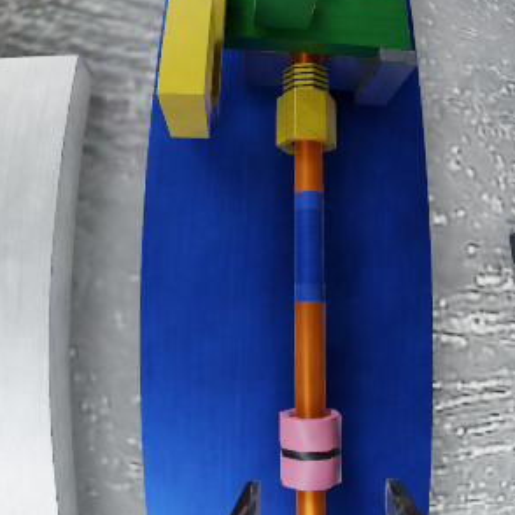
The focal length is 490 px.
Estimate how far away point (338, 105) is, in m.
0.16
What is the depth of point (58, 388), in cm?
14.2
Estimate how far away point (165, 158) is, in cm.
15.2
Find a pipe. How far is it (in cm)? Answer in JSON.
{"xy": [314, 402], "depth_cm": 12.2}
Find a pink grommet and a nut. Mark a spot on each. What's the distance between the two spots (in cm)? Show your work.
Pink grommet: at (305, 452), depth ≈ 11.5 cm
Nut: at (310, 121), depth ≈ 13.3 cm
Offset in the image plane ≈ 8.7 cm
Depth offset = 13.3 - 11.5 = 1.8 cm
Distance = sqrt(offset in the image plane^2 + depth offset^2) = sqrt(8.7^2 + 1.8^2) = 8.9 cm
